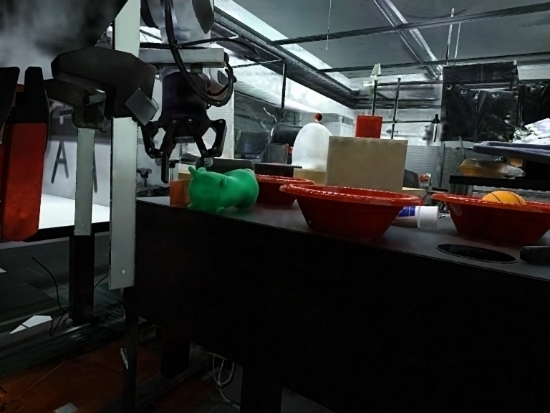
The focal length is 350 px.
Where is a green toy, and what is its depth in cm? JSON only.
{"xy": [205, 191], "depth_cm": 48.8}
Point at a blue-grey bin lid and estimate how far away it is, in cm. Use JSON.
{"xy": [537, 155], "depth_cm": 70.3}
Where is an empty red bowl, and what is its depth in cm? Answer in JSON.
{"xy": [361, 205], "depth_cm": 36.9}
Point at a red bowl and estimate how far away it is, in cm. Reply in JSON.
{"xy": [465, 219], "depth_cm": 46.4}
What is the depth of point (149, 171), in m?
1.022
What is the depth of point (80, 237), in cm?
146.3
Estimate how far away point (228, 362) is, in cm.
135.3
